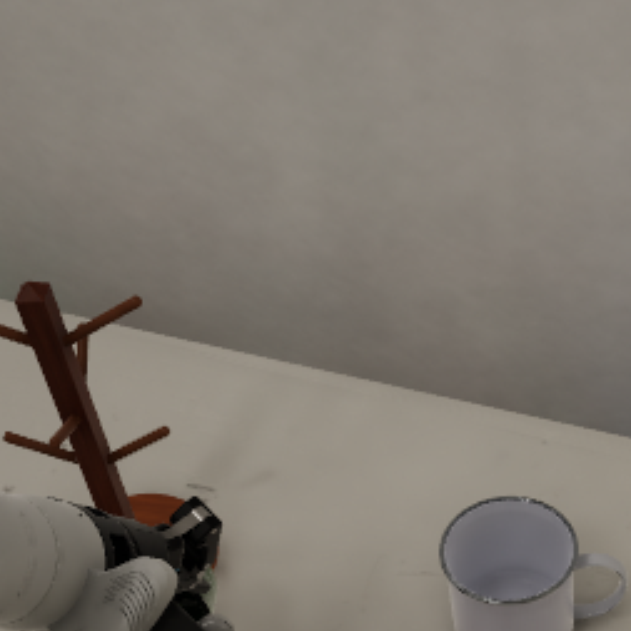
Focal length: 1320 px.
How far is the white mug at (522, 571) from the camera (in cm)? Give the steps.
True size ≈ 12.6 cm
Edges: (454, 628), (573, 530)
Size in pixels = √((573 - 454)² + (628 - 530)²) = 154 px
Depth = focal length · true size / size in pixels = 1320 · 12.6 / 154 = 108.0 cm
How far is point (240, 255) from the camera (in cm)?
150.6
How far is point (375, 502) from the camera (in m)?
1.196
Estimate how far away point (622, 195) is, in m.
1.246
